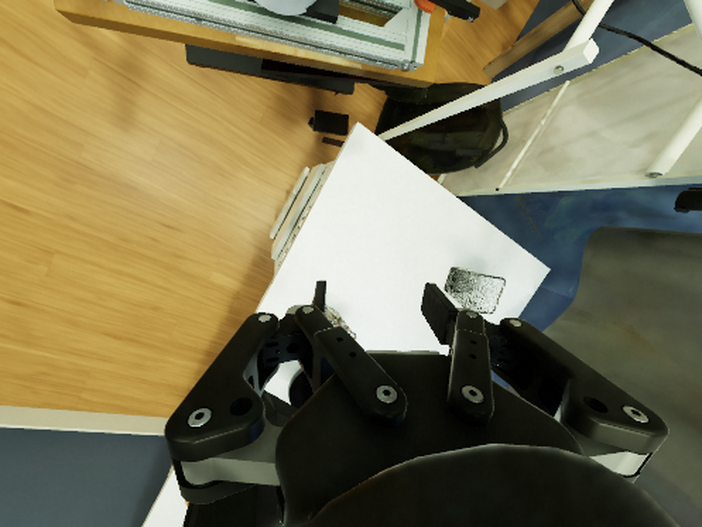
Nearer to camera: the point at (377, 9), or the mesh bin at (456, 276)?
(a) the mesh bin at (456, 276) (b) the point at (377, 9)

b

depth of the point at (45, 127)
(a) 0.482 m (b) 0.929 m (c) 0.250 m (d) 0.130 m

b

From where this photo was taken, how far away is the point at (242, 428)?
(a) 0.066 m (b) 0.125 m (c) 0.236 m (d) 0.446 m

a

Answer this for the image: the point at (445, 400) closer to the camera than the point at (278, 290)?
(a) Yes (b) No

a

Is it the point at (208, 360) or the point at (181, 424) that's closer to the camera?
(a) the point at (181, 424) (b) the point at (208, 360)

a

